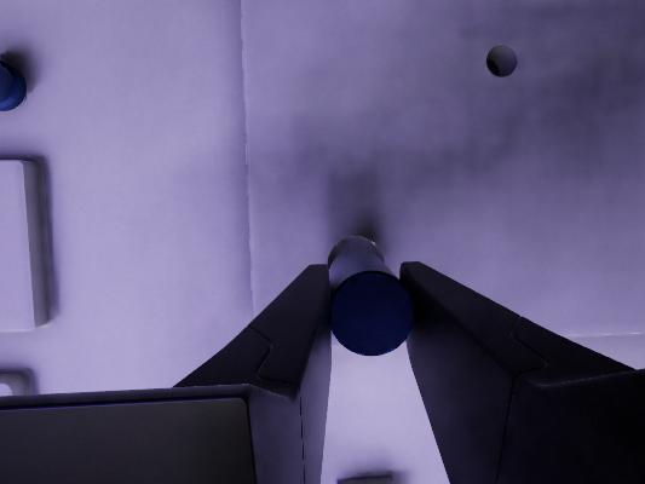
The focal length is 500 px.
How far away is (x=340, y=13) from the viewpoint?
14.1cm

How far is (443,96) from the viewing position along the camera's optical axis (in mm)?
144

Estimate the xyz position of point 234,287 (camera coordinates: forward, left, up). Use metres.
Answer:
(0.161, 0.028, -0.014)

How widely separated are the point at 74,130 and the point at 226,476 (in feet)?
0.480

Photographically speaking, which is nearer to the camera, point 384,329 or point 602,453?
point 602,453

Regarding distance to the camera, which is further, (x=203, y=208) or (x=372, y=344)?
(x=203, y=208)

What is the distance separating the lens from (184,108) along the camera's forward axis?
0.512 ft

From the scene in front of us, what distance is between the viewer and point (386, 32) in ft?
0.465

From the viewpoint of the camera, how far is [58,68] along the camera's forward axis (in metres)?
0.154

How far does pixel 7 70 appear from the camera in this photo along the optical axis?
150 millimetres

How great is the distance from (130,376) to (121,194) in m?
0.058

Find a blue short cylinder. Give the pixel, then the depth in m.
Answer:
(361, 326), 0.092 m

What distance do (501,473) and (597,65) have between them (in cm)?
12.8

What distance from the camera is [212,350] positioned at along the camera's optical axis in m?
0.162

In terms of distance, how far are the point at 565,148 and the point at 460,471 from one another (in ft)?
0.348

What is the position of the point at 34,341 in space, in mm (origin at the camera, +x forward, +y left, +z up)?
(161, 90, -31)

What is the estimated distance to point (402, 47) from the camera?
0.467 ft

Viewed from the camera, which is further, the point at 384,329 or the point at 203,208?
the point at 203,208
